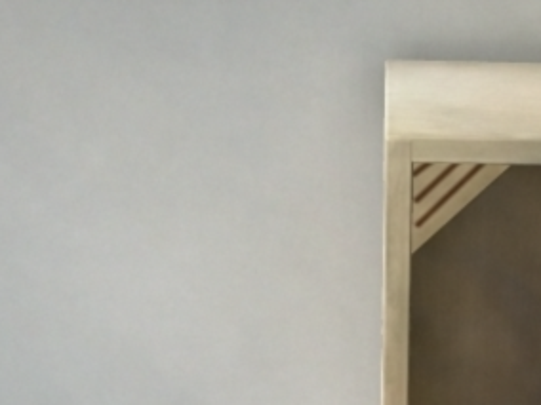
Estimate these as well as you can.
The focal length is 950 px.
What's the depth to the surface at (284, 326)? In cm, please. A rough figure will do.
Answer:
22 cm
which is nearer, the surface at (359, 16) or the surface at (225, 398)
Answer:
The surface at (359, 16)
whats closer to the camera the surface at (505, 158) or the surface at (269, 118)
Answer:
The surface at (505, 158)
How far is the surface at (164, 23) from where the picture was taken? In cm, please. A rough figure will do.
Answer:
20 cm
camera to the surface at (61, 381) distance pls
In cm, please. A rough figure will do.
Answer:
23 cm
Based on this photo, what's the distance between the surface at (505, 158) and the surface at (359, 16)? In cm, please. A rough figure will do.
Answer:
7 cm
